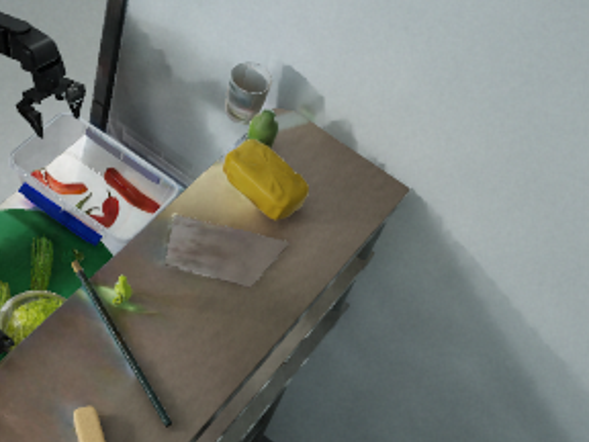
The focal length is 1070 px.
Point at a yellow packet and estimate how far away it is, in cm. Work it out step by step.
Location: (254, 168)
Edges: (232, 149), (296, 208)
Size in the image = √((296 − 232)² + (208 − 149)²) = 87 px
Real size ≈ 17.2 cm
Depth = focal length × real size ÷ size in the image = 1070 × 17.2 ÷ 87 = 211.5 cm
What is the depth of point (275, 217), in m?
2.084
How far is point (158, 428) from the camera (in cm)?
180.6
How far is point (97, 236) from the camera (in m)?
2.451
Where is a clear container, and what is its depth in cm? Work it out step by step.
Location: (250, 97)
Edges: (240, 124), (255, 63)
Size in the image = √((255 − 240)² + (124 − 63)²) = 63 px
Real size ≈ 12.7 cm
Depth = focal length × real size ÷ size in the image = 1070 × 12.7 ÷ 63 = 215.7 cm
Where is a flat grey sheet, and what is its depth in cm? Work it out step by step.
Location: (203, 252)
Edges: (169, 238), (269, 265)
Size in the image = √((269 − 169)² + (265 − 238)²) = 104 px
Real size ≈ 19.6 cm
Depth = focal length × real size ÷ size in the image = 1070 × 19.6 ÷ 104 = 201.7 cm
